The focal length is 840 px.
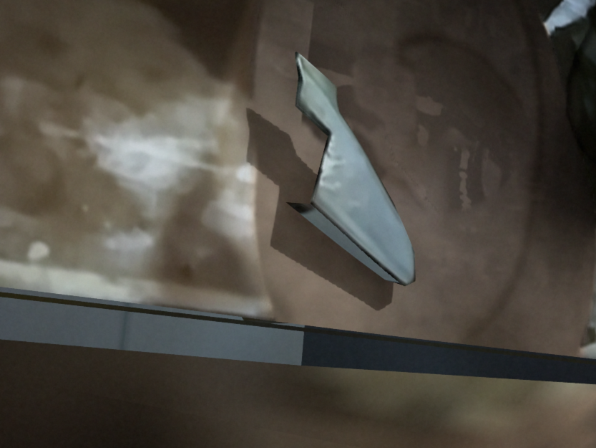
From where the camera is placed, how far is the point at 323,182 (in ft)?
1.089

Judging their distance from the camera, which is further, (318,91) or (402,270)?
(402,270)

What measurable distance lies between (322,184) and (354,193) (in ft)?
0.060

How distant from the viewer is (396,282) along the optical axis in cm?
36.1

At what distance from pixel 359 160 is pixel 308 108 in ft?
0.111

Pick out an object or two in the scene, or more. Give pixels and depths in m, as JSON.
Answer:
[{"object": "folded pale grey scrap", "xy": [348, 216], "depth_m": 0.340}]

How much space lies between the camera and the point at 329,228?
34.7 cm

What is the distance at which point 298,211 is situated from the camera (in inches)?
13.85

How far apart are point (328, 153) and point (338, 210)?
23mm

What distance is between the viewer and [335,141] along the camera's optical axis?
33.5 cm

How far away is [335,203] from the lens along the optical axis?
336 millimetres

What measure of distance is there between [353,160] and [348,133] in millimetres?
11

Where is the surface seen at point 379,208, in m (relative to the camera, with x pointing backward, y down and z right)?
(-0.354, -0.007, 0.034)

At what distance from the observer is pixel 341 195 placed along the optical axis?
338 mm

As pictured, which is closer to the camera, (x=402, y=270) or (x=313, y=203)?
(x=313, y=203)

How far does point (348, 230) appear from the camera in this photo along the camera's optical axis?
1.116ft

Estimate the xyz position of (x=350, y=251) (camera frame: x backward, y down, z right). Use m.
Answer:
(-0.361, 0.012, 0.022)
